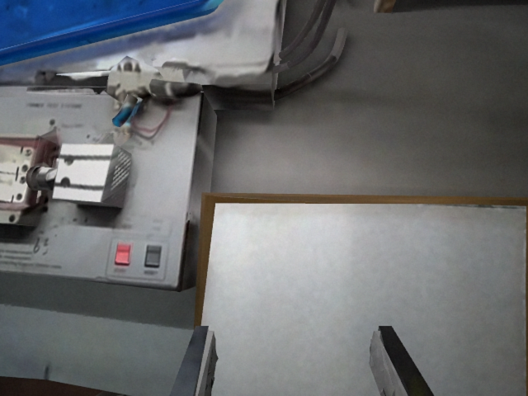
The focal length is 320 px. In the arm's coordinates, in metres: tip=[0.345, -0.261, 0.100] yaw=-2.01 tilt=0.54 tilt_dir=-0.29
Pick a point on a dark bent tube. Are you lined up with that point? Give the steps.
Dark bent tube: at (340, 42)
Spot straight below the gripper: (293, 290)
Error right in the picture ~ 0.056 m
Error up in the picture ~ 0.258 m
Picture right, in the arm's axes = (cos(yaw), sin(yaw)) = (cos(-2.01), sin(-2.01)) = (-0.425, -0.905)
Picture up, in the arm's axes = (-sin(yaw), cos(yaw)) = (0.905, -0.425)
Move = error right * picture right + error up * picture up = 0.056 * (-0.425, -0.905) + 0.258 * (0.905, -0.425) = (0.210, -0.160) m
Target = tip + move = (0.345, -0.261) + (0.210, -0.160) = (0.555, -0.421) m
Length of the move = sqrt(0.210**2 + (-0.160)**2) = 0.264 m
Lined up (within 0.02 m)? 0.264 >= 0.02, so no
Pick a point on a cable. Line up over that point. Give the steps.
Cable: at (319, 4)
Spot straight below the gripper: (293, 290)
Error right in the picture ~ 0.023 m
Error up in the picture ~ 0.214 m
Picture right, in the arm's axes = (cos(yaw), sin(yaw)) = (cos(-2.01), sin(-2.01)) = (-0.425, -0.905)
Picture up, in the arm's axes = (-sin(yaw), cos(yaw)) = (0.905, -0.425)
Move = error right * picture right + error up * picture up = 0.023 * (-0.425, -0.905) + 0.214 * (0.905, -0.425) = (0.184, -0.112) m
Target = tip + move = (0.345, -0.261) + (0.184, -0.112) = (0.529, -0.373) m
Length of the move = sqrt(0.184**2 + (-0.112)**2) = 0.215 m
Already lined up (within 0.02 m)? 0.215 >= 0.02, so no
